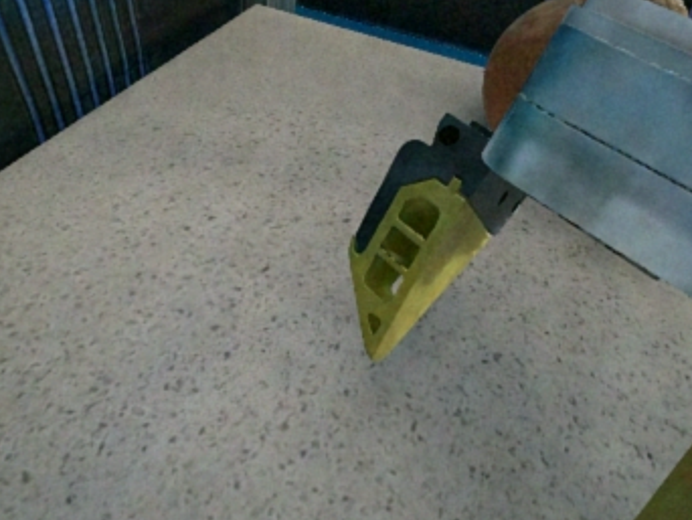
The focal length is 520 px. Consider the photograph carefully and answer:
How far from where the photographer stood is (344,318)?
247 millimetres

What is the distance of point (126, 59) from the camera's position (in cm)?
38.8

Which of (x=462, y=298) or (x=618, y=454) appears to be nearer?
(x=618, y=454)

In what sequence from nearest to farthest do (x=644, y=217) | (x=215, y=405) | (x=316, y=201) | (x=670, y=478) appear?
(x=644, y=217) → (x=670, y=478) → (x=215, y=405) → (x=316, y=201)

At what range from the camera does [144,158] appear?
306 millimetres

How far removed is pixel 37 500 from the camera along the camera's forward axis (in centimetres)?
18.0

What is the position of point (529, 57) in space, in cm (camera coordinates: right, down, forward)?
(10.7, -11.9, 30.1)

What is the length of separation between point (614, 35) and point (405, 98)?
34.3 centimetres

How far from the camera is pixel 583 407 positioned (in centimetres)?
23.2

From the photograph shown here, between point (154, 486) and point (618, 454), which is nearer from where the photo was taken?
point (154, 486)

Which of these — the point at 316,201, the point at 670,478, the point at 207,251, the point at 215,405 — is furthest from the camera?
the point at 316,201

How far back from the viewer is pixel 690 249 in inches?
2.58

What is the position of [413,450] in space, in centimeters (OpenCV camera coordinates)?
(2.6, 7.3, 20.9)

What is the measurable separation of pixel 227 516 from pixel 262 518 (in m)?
0.01

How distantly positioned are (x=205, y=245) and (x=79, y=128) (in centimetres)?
13.0

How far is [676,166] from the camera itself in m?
0.06

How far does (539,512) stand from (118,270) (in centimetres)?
20.5

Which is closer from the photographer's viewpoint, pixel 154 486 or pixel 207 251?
pixel 154 486

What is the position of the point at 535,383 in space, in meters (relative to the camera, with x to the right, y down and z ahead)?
(0.083, 0.054, 0.237)

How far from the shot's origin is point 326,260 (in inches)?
10.64

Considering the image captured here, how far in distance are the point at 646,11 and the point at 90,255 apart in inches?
9.74

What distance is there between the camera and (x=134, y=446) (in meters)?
0.20

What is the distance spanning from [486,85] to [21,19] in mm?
284
